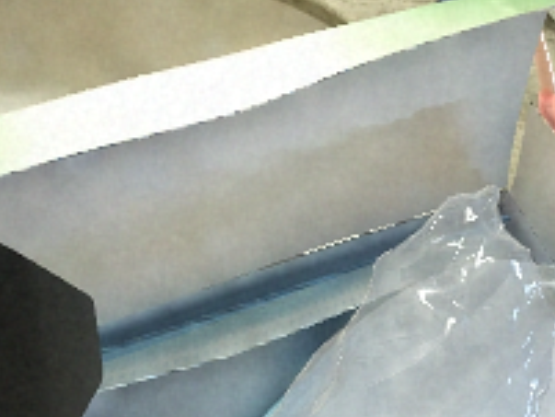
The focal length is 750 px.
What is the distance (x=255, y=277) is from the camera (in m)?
0.241

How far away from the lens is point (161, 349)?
8.92 inches

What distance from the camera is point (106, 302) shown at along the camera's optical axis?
0.224m

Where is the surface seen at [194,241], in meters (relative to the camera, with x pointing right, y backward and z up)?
(-0.023, -0.219, -0.009)

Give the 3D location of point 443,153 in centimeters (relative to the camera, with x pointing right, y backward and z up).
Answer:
(5.2, -22.8, 1.7)

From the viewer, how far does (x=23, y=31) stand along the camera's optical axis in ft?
1.851

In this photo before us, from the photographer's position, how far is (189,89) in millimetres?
163

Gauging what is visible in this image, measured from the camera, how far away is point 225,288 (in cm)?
24.0

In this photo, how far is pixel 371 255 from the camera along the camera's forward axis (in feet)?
0.847

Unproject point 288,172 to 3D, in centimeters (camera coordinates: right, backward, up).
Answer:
(0.4, -21.0, 1.0)

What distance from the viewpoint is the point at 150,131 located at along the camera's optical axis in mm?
154

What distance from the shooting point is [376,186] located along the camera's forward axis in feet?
0.750
